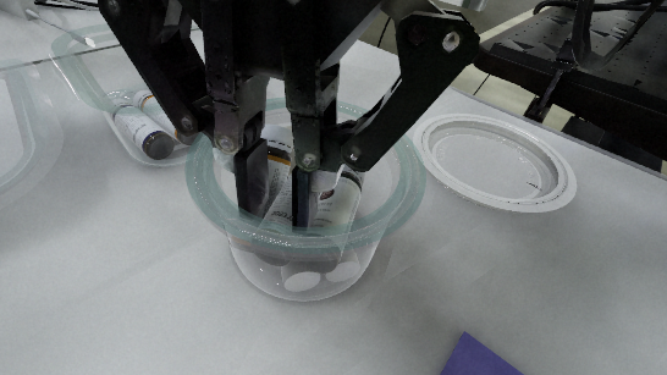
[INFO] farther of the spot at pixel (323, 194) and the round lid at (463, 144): round lid at (463, 144)
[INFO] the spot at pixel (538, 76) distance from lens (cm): 41.6
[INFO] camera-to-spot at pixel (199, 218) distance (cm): 22.1
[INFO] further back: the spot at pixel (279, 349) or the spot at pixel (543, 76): spot at pixel (543, 76)
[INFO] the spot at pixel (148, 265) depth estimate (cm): 19.1
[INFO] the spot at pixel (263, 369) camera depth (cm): 15.9
